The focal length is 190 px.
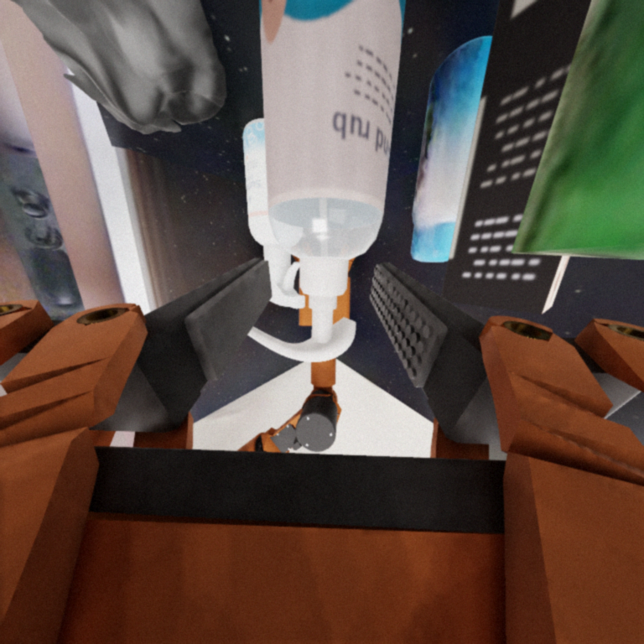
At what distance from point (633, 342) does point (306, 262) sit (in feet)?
0.340

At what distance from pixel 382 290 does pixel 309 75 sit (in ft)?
0.279

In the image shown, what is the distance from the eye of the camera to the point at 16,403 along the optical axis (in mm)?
18

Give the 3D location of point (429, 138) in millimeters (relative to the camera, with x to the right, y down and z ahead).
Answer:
(80, -137, 140)

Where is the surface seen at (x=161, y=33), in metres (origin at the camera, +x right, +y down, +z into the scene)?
(-0.093, -0.166, 0.108)

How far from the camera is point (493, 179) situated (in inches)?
3.95

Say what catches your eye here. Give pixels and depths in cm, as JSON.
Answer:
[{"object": "hand rub pump bottle", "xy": [337, 131], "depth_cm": 7.4}]

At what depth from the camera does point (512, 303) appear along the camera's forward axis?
0.101m

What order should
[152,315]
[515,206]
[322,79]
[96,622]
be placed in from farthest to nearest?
[515,206] → [322,79] → [152,315] → [96,622]

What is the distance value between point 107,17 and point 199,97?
0.061 metres

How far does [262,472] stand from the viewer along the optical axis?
0.058 feet

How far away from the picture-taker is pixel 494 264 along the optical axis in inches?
4.11

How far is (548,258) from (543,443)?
12.0 centimetres

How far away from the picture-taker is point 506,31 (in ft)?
0.295

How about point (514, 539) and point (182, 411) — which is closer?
point (514, 539)

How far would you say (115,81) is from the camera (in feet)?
0.416

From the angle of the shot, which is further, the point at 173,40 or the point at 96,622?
the point at 173,40

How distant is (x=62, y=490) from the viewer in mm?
13
